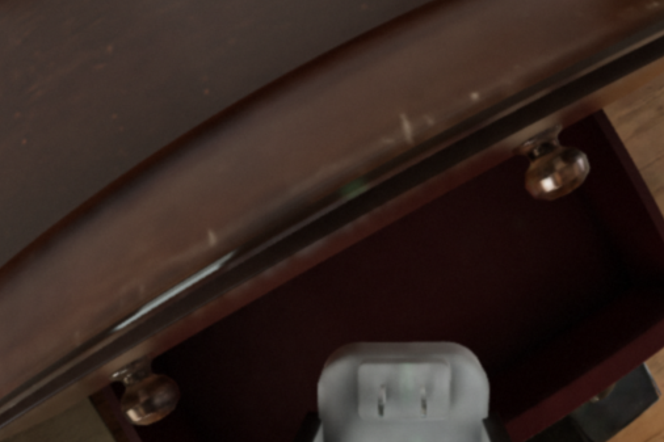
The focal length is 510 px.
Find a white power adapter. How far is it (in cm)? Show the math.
Pixel: (385, 440)
Edges: (322, 422), (481, 422)
Span in the image = 481 - 322 = 159 px
Physical span ≈ 5.5 cm
Depth = focal length · physical span / span in the image = 510 · 5.5 / 159 = 17.6 cm
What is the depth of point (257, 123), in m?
0.086
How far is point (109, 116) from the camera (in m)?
0.105
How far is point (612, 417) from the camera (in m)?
0.649
